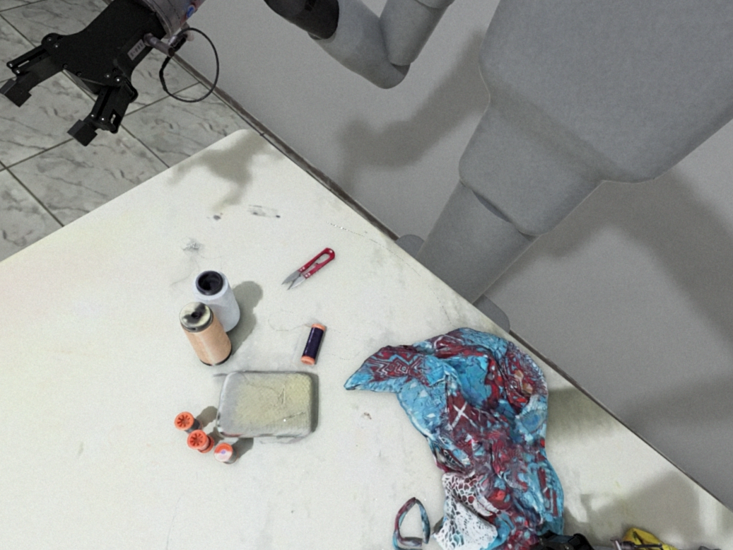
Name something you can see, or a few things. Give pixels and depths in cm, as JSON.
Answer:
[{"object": "pincushion", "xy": [244, 412], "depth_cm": 48.3}, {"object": "red thread snips", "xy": [290, 276], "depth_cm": 61.8}, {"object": "peach thread cone", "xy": [199, 334], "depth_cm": 44.6}]

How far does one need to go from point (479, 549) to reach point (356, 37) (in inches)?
27.68

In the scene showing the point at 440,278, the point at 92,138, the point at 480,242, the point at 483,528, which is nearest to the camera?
the point at 92,138

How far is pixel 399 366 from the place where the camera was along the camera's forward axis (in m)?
0.562

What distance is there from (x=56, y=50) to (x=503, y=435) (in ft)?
2.209

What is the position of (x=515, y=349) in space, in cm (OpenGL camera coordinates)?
(24.1, -12.2, -62.0)

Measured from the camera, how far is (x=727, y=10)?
0.291m

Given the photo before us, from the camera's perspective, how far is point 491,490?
50.7 centimetres

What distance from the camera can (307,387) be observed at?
1.681 feet

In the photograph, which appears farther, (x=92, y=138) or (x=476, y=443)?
(x=476, y=443)

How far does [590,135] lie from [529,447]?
411mm

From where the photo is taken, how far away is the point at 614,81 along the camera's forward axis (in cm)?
36.8

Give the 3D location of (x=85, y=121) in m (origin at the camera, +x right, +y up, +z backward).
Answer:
(-0.260, 0.141, -0.369)

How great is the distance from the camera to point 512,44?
0.414 meters

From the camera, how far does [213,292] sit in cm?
46.9

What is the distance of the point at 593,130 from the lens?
40.5 cm

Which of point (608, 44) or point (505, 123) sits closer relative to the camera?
point (608, 44)

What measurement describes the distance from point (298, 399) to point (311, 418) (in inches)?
1.15
